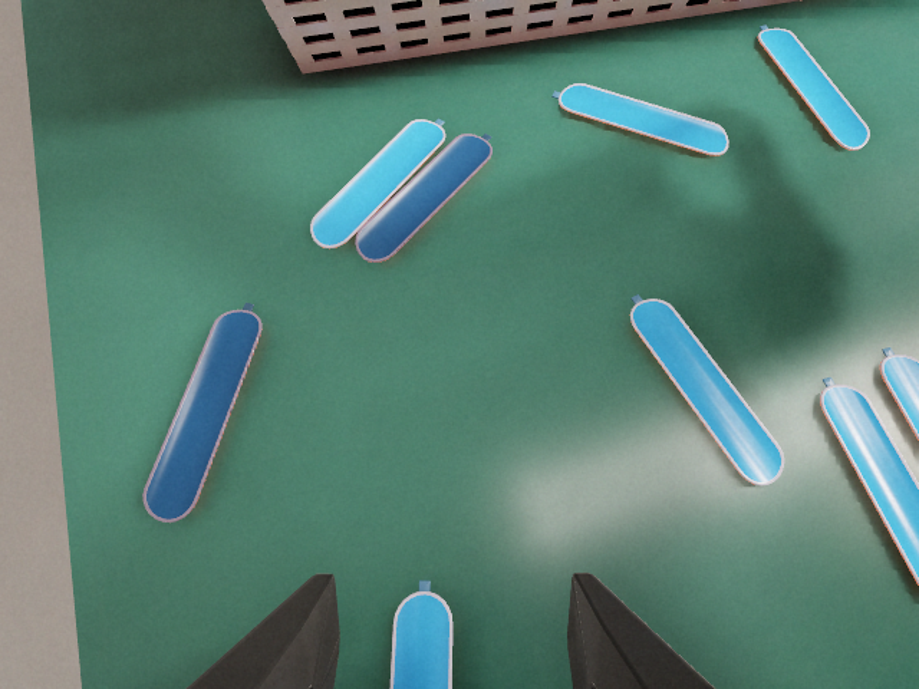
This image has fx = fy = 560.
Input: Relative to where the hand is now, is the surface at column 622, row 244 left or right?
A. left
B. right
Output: B
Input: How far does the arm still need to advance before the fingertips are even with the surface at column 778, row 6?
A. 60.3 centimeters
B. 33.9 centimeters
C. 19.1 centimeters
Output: C
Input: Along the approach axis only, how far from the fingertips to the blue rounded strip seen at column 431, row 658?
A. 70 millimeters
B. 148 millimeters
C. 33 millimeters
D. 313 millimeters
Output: C
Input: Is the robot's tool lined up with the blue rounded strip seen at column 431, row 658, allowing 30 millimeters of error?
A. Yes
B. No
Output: B
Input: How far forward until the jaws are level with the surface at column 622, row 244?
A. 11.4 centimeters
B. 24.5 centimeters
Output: A
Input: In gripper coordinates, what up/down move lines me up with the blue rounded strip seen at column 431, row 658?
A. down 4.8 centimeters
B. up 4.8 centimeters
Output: A
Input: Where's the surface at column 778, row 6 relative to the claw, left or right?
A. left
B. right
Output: B
